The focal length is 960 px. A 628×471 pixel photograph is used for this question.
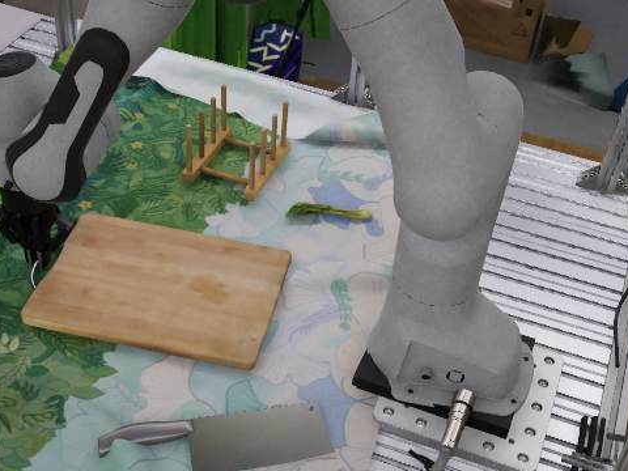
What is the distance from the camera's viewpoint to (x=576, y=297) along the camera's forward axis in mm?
1482

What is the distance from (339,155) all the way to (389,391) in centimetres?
57.6

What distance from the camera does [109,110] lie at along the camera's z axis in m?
1.236

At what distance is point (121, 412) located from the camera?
1.248 meters

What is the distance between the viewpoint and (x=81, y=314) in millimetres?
1350

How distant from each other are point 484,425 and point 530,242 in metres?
0.438

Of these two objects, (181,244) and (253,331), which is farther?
(181,244)

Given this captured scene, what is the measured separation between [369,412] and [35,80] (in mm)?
604

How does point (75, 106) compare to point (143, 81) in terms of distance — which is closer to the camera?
point (75, 106)

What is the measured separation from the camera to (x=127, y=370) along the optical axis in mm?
1301

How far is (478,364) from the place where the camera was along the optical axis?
1207mm

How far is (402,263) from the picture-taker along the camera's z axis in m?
1.170

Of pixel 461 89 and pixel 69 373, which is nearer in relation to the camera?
pixel 461 89

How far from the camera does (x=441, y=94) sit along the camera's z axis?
0.996 metres

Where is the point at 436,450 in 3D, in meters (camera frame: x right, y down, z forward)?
(0.159, 0.280, 1.255)

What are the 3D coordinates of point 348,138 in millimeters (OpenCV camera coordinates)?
(62, -174, 1725)

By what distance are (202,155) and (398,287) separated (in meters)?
0.572
